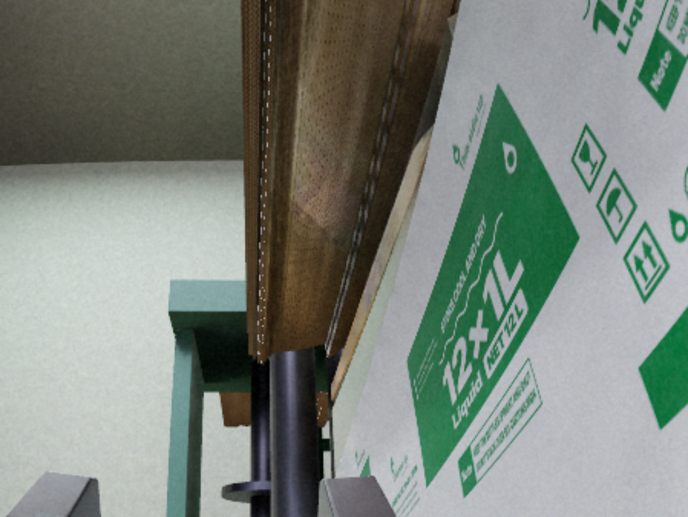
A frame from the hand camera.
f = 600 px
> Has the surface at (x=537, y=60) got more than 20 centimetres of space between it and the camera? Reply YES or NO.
YES.
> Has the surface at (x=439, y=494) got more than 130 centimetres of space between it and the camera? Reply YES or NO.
NO.
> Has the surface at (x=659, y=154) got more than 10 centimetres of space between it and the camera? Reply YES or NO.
YES.
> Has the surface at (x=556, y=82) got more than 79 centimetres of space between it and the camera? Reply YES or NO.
NO.
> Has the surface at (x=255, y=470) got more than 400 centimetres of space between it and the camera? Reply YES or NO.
NO.
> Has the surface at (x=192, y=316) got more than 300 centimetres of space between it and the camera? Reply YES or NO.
NO.
